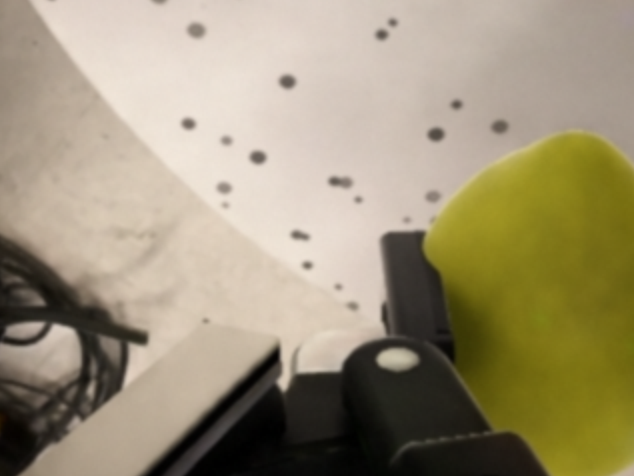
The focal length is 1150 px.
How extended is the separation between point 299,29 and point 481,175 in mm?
68

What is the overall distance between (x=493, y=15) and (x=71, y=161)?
0.788 m

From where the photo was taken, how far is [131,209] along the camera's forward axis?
0.994 m

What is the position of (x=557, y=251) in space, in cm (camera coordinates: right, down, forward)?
(2.9, 0.2, 13.9)

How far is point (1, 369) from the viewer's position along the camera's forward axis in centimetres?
113.7

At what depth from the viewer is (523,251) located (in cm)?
14.1

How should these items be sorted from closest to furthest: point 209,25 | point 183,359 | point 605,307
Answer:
point 183,359, point 605,307, point 209,25

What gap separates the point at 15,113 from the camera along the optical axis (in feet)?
3.035

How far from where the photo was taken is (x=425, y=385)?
4.67 inches

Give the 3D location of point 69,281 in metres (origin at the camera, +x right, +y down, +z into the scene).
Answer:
(-0.228, 0.039, 1.054)

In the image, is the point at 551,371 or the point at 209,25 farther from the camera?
the point at 209,25

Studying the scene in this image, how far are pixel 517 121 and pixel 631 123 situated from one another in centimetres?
2.2

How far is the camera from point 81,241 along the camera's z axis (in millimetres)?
1020

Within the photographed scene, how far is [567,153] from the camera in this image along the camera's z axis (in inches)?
5.52

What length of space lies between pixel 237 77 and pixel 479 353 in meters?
0.092

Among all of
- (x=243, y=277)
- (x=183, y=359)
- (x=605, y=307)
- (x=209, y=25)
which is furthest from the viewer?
(x=243, y=277)

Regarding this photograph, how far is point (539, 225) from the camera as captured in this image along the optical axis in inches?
5.52

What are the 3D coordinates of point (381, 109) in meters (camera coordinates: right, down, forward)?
(0.012, -0.025, 0.222)

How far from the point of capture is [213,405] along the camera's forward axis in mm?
109

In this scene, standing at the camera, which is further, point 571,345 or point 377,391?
point 571,345

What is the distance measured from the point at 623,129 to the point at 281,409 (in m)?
0.131

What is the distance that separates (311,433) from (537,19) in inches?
4.50

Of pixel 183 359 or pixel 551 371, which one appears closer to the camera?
pixel 183 359
